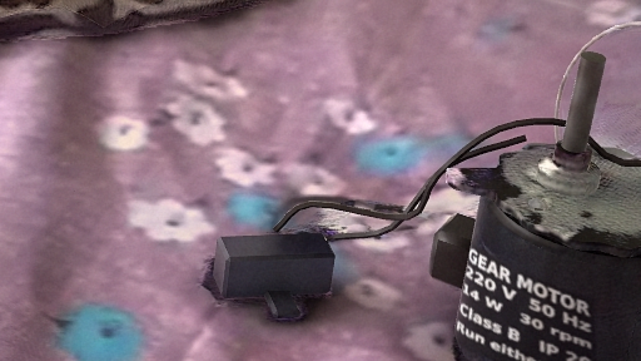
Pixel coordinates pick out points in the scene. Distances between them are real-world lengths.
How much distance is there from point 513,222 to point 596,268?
0.025 metres

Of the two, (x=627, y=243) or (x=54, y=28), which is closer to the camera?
(x=627, y=243)

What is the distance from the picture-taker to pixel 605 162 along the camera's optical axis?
479mm

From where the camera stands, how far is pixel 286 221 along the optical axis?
19.44 inches

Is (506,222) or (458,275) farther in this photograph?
(458,275)

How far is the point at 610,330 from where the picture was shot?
0.447 m

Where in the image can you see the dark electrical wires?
(401, 217)

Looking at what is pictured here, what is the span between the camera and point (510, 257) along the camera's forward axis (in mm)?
450

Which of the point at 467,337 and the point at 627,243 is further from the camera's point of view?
the point at 467,337

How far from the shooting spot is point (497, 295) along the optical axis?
1.498 feet

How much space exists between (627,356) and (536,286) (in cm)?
3.2

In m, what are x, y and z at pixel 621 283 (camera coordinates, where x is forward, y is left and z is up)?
(0.441, -0.076, -0.026)

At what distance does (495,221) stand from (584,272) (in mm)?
28

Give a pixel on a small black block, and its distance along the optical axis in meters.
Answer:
[298, 262], 0.489 meters

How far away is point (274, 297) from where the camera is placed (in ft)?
1.599

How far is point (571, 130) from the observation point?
45.7 cm

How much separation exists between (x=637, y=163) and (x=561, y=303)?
4.5 cm

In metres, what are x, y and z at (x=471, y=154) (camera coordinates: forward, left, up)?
(0.476, -0.041, 0.007)

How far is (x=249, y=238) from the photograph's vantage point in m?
0.493
